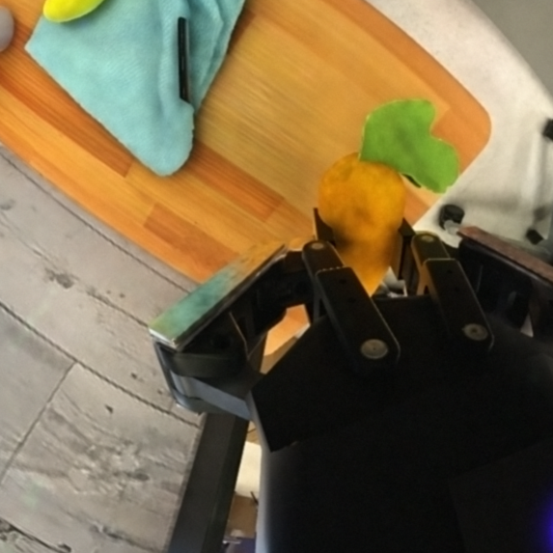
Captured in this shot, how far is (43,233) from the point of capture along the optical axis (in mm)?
219

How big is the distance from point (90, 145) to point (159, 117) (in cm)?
7.3

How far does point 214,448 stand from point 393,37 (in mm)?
261

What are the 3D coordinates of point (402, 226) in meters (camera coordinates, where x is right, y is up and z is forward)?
(0.054, 0.020, 0.141)

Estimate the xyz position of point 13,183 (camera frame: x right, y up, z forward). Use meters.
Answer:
(-0.215, 0.063, 0.218)

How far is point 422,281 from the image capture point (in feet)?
0.358

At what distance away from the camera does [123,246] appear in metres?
0.263

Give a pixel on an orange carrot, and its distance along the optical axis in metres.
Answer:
(399, 131), 0.134 metres

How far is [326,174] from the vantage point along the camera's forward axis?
0.467ft

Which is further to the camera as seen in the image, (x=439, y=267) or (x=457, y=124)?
(x=457, y=124)

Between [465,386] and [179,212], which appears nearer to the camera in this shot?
[465,386]

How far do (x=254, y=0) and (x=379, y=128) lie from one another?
11.6 cm

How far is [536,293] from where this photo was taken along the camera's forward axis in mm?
90

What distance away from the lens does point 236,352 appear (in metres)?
0.085

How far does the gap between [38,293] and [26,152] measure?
133 mm

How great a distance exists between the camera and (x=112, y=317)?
224 millimetres

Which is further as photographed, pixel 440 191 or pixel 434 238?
pixel 440 191

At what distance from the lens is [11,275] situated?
0.185 m
